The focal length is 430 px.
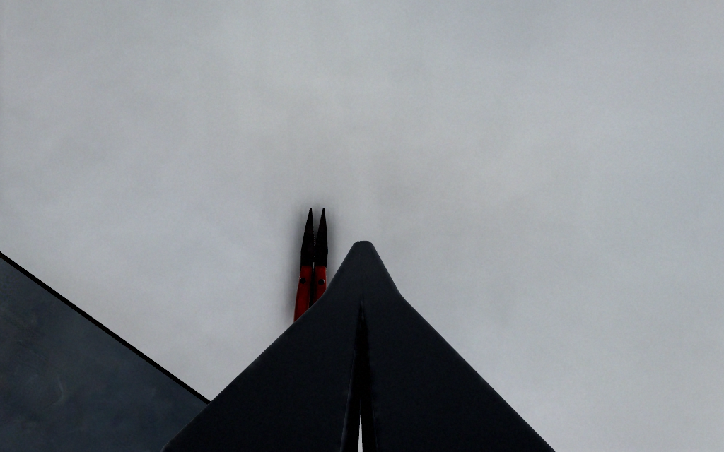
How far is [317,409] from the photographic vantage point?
0.052 metres

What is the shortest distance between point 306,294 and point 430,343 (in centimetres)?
15.4

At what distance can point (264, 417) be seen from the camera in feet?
0.164

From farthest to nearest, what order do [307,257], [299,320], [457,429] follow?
[307,257] > [299,320] > [457,429]

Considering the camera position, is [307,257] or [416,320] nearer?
[416,320]

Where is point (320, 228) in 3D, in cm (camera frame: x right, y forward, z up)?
(-2.0, 20.9, -0.1)

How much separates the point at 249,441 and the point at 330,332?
0.078 ft

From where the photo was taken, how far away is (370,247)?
0.108 meters

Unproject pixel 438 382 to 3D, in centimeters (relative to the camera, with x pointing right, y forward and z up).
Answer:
(1.0, 5.7, -2.1)

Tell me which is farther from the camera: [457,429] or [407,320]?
[407,320]

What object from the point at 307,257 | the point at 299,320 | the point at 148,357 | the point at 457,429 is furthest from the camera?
the point at 148,357

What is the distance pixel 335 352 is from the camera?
0.063m

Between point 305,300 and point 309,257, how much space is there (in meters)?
0.022

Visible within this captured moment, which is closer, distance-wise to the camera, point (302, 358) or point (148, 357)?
point (302, 358)

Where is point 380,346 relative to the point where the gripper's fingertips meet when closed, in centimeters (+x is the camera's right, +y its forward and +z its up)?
(0.2, -5.4, -0.9)

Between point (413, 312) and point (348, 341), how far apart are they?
1.5cm

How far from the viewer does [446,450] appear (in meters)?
0.046

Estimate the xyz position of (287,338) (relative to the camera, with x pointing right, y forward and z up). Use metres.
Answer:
(-0.012, 0.067, -0.017)

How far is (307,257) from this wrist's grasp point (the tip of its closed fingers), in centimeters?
9.7

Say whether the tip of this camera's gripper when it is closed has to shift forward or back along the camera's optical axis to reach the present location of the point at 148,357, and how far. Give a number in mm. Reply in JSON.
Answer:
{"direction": "forward", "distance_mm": 114}

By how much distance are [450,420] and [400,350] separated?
0.049ft

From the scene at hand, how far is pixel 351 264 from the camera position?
3.81 inches

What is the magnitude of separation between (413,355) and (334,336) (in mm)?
13

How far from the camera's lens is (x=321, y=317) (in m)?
0.073

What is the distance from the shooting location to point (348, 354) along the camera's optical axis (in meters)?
0.063

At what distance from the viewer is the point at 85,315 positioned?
0.226 meters
